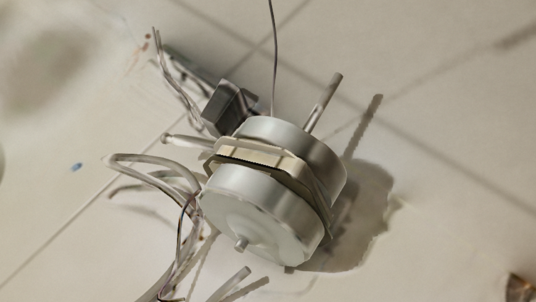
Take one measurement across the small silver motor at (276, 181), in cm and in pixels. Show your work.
Physical size ≈ 11.0 cm
Edges: (254, 116), (305, 261)
Size in pixels = √((305 - 254)² + (261 - 116)²) = 154 px
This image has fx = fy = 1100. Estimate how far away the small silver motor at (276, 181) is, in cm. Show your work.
Depth = focal length × physical size / size in pixels = 1100 × 11.0 / 154 = 78.6 cm
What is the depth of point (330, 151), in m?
0.79
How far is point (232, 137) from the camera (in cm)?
78.8
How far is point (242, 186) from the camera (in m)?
0.75
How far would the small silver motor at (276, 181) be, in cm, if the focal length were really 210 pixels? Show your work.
Depth = focal length × physical size / size in pixels = 210 × 11.0 / 154 = 15.0 cm
